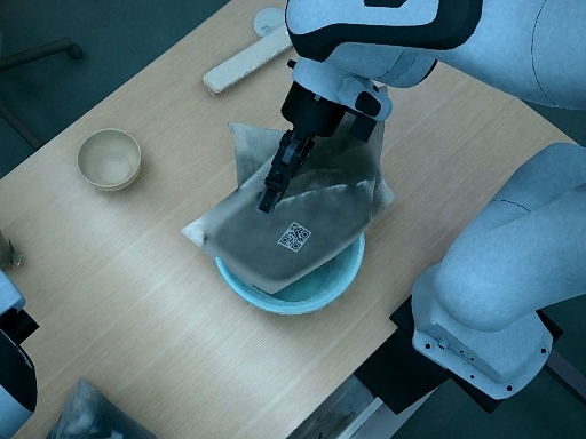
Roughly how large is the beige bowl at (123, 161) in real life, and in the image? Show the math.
Real span ~ 10.1 cm
Opposite edges: (87, 181), (132, 136)
Span in pixels = sqrt((132 - 87)**2 + (181 - 136)**2) = 64 px
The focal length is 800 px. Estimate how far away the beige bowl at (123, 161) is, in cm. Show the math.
Depth = focal length * real span / span in pixels = 800 * 10.1 / 64 = 126.2 cm
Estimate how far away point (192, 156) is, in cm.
130.7
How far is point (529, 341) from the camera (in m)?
1.13
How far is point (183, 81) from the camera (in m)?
1.35
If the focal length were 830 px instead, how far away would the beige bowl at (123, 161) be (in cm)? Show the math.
Depth = focal length * real span / span in pixels = 830 * 10.1 / 64 = 131.0 cm
